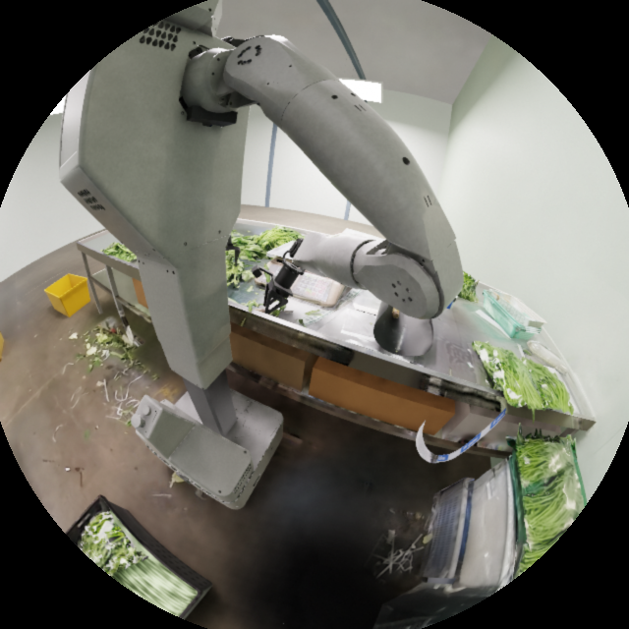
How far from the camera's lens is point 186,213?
355 millimetres

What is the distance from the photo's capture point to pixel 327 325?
0.727 meters

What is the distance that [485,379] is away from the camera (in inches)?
23.07

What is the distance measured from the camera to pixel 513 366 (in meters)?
0.539

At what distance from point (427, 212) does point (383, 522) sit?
124.9cm

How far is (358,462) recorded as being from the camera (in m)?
1.032

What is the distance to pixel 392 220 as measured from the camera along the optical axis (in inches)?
8.99

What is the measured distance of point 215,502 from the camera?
0.742 metres

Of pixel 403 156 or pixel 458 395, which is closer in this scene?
pixel 403 156

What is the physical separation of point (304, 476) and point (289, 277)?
0.956m

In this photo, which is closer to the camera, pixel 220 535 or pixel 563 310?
pixel 220 535

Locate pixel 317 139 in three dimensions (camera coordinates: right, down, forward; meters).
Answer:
(0.004, -0.201, 0.209)

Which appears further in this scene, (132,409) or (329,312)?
(132,409)

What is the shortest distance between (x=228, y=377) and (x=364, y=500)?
43.47 inches

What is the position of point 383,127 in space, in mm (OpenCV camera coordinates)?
(78, -211, 189)

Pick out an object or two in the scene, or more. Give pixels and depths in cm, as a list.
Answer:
- plastic baskets (504, 314): 85.0 cm

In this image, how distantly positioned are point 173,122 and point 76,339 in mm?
2338

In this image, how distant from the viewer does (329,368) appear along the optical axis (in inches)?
31.89
